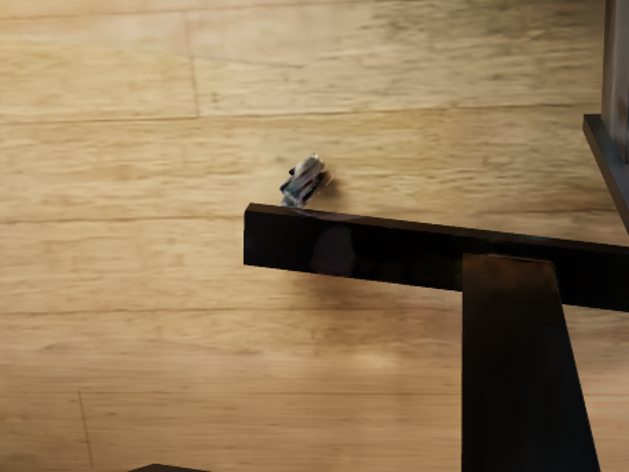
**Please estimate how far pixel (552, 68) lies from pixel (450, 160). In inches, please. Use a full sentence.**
A straight line from pixel (552, 68) to pixel (450, 160) would be 6.6 inches long.

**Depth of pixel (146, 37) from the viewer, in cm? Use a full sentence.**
The range from the camera to pixel (146, 37) is 121.0 centimetres.

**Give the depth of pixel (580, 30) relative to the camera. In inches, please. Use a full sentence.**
The z-distance from the camera to pixel (580, 30) is 44.7 inches.

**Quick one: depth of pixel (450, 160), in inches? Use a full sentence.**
The distance between the lens and pixel (450, 160) is 47.8 inches.

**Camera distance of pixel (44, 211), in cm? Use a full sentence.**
The camera sees pixel (44, 211) at a depth of 131.7 centimetres.

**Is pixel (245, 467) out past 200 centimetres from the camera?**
Nope

